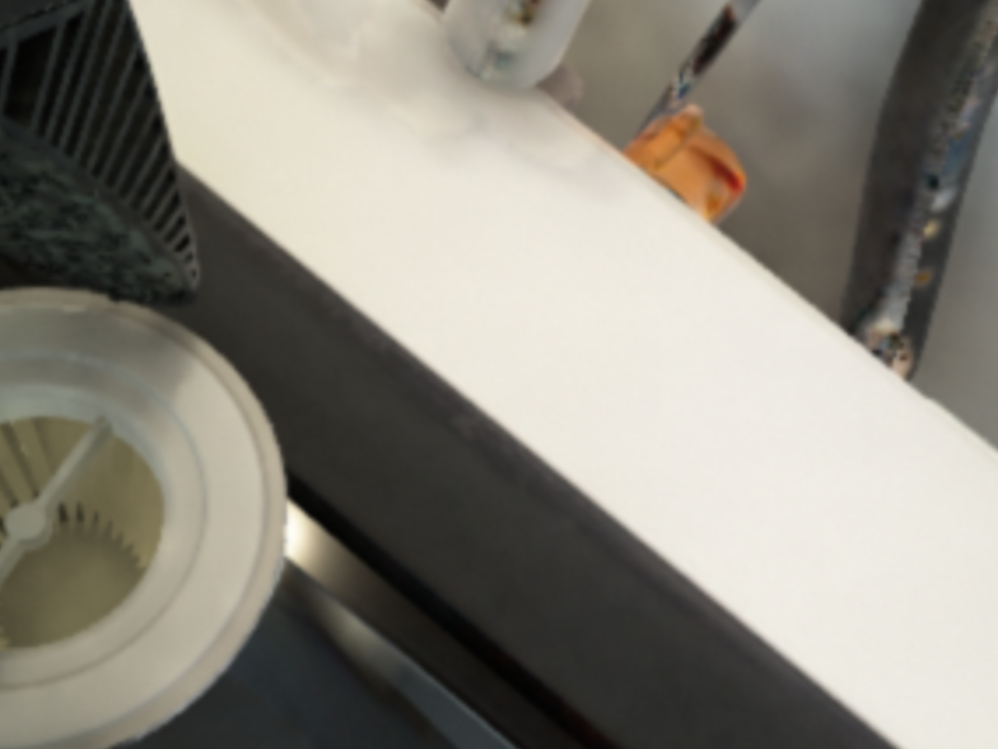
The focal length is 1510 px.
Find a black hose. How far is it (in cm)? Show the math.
Location: (954, 103)
Opposite edges: (900, 53), (997, 92)
Size in pixels = √((997 − 900)² + (92 − 53)²) = 105 px
True size ≈ 3.7 cm
Distance from the camera = focal length × true size ÷ size in pixels = 1510 × 3.7 ÷ 105 = 53.2 cm
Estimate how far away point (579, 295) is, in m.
0.395
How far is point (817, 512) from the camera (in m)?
0.384
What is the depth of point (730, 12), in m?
0.477
